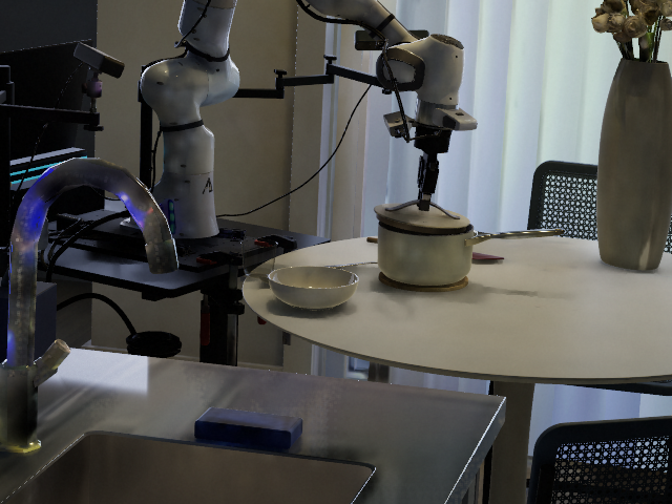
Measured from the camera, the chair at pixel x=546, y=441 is 307 cm away.
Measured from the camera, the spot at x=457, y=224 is 416 cm away.
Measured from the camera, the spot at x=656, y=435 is 311 cm away.
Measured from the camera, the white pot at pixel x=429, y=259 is 412 cm away.
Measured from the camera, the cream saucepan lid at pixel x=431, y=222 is 414 cm away.
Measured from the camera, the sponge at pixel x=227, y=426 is 261 cm away.
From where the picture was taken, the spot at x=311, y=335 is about 381 cm away.
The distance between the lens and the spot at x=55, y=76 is 468 cm.
